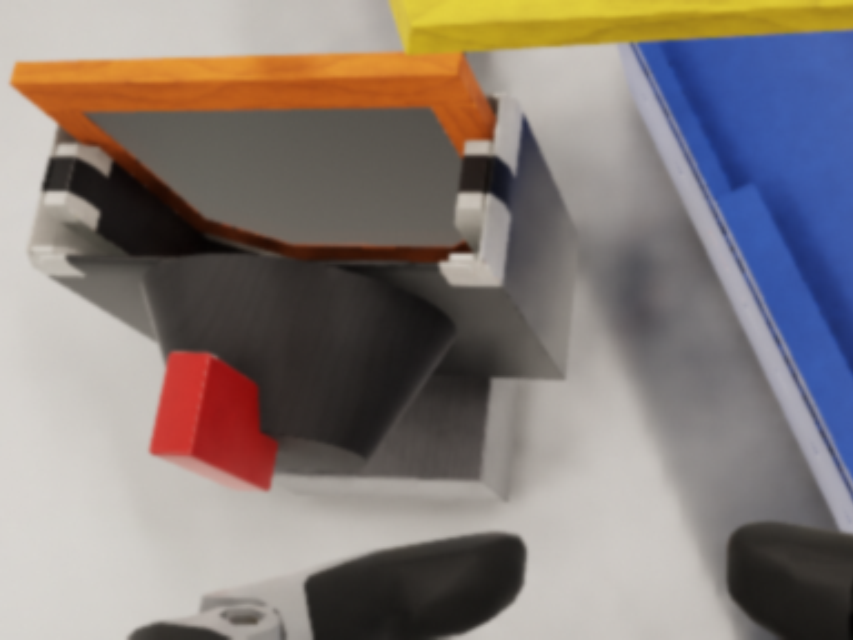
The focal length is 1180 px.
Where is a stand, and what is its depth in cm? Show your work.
Pixel: (454, 343)
Edge pixels: (84, 297), (573, 297)
Apparent span = 573 - 84 = 489 px
Real span ≈ 15.1 cm
Depth = focal length * real span / apparent span = 1180 * 15.1 / 489 = 36.4 cm
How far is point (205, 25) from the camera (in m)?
0.535
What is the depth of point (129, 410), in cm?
47.9
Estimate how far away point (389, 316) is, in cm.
32.2
